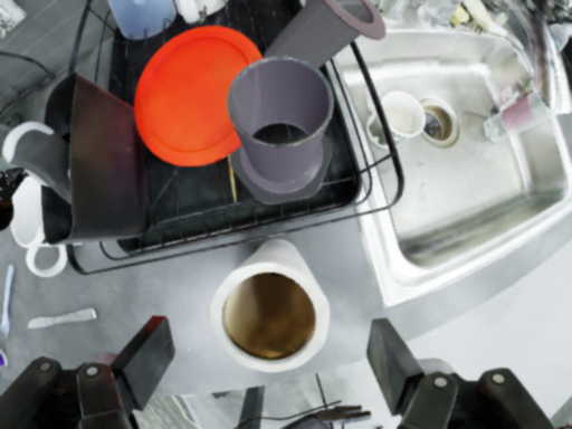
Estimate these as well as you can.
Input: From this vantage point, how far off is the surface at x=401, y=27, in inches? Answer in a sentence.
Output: That's 13 inches.
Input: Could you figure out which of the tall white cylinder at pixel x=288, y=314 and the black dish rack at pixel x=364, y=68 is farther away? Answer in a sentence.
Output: That's the black dish rack.
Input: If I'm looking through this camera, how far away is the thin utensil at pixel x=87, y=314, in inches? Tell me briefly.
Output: About 12 inches from the camera.
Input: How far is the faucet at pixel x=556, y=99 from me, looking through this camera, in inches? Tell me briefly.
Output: 6 inches from the camera.
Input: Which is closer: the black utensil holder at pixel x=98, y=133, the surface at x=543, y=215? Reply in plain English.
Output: The black utensil holder at pixel x=98, y=133, by the look of it.
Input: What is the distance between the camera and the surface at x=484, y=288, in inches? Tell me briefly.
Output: Somewhere near 12 inches.
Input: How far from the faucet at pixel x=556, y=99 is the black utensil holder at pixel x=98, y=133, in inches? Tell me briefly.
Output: Best guess: 18 inches.
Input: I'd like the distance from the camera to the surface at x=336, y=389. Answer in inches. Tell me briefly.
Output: 44 inches from the camera.
